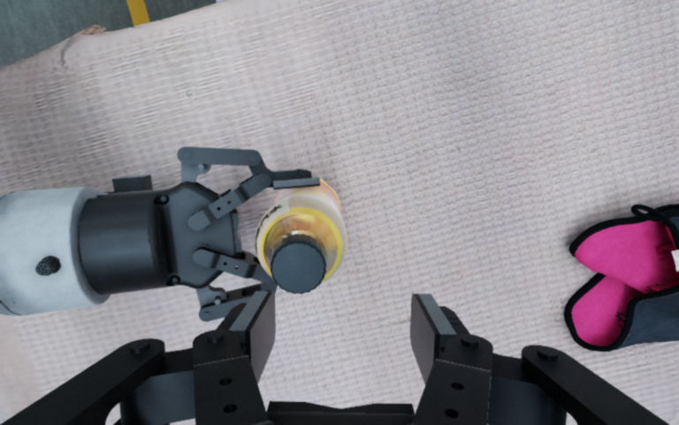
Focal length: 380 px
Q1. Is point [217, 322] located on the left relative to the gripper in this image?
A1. Yes.

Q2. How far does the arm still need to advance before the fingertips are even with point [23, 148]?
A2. 26.7 centimeters.

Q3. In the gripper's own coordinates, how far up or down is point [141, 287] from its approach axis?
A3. 3.1 centimeters down.

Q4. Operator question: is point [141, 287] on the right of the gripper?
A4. No.

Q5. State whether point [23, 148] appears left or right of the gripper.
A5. Left.

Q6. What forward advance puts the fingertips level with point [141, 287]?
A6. 12.0 centimeters.

